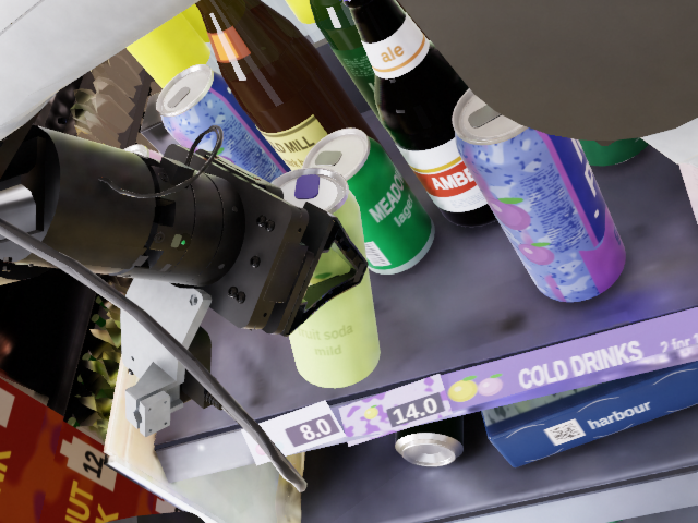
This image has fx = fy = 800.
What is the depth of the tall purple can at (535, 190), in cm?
47.9
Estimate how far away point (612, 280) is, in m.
0.539
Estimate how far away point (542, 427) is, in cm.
70.7
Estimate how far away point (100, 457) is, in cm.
186.2
